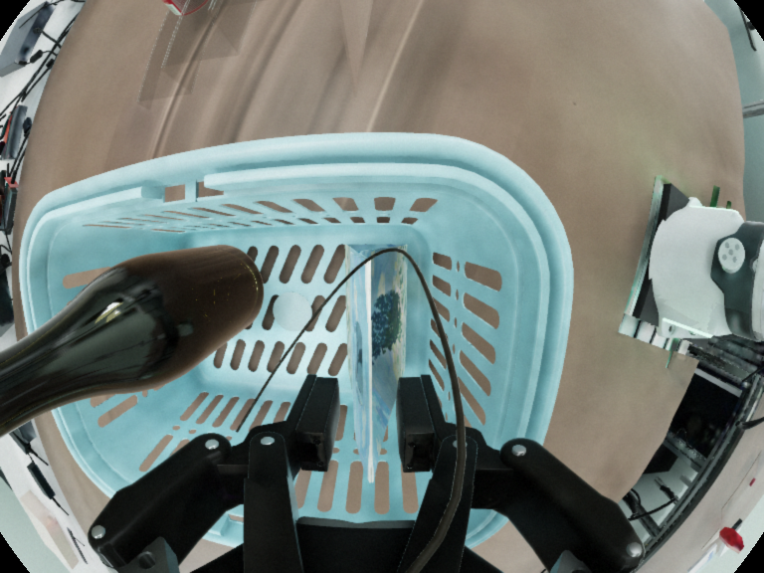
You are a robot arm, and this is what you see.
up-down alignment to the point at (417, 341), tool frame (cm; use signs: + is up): -2.6
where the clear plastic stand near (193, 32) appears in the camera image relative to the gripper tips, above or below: above
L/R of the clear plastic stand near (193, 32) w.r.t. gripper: left
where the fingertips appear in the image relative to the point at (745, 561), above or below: above
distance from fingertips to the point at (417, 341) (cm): 15.3
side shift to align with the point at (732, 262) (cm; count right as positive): 32.0
